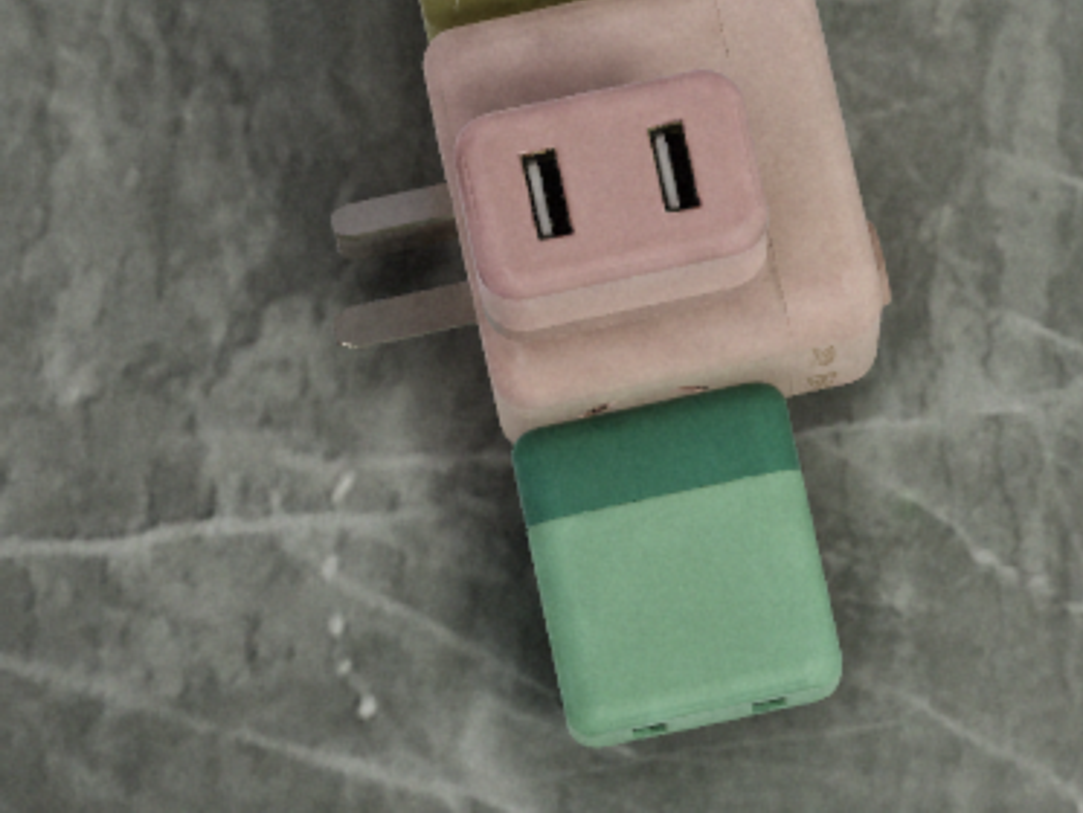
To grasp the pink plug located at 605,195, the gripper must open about 41 millimetres.
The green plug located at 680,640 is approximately 41 millimetres in width.
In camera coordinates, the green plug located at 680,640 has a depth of 1096 millimetres.
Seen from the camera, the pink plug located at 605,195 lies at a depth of 1038 millimetres.
